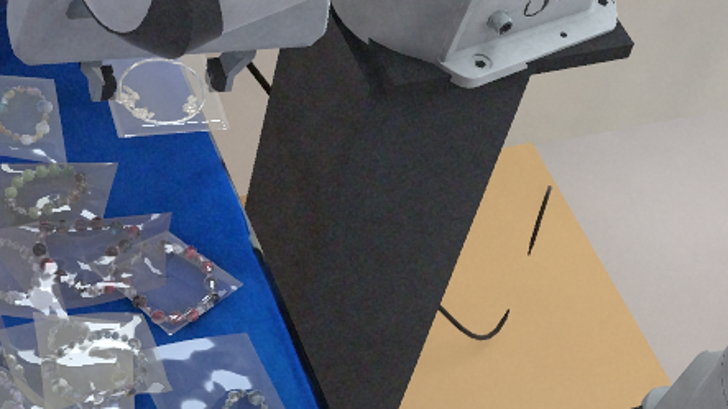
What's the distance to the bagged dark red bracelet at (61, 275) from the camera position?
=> 0.99 m
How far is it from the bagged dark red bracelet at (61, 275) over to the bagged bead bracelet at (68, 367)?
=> 0.07 m
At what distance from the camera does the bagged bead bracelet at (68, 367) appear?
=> 0.95 m
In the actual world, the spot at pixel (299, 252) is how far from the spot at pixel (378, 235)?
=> 0.08 m
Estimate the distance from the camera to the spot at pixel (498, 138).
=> 1.29 m
